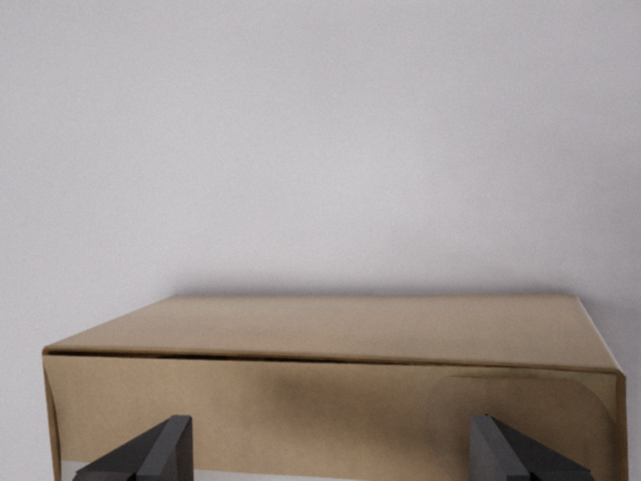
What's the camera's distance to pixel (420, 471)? approx. 21.0 cm
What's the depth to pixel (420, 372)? approx. 20.2 cm
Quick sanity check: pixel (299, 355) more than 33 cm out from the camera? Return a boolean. false
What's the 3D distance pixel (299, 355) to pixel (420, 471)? approx. 5.9 cm
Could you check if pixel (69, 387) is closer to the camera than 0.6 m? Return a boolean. true
